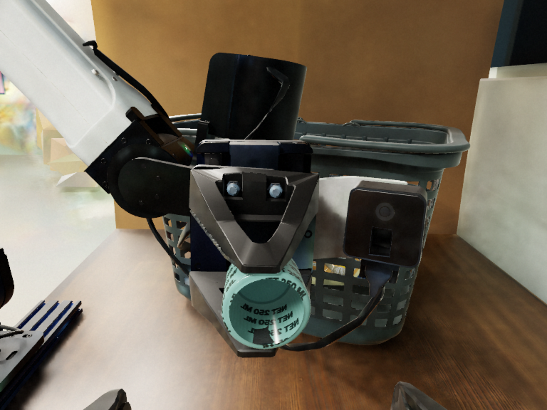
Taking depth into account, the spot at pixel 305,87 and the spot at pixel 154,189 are 644mm apart.
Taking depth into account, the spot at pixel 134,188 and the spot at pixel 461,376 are 441mm apart.
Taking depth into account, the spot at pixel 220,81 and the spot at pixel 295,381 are 355mm apart.
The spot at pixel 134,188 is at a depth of 281mm.
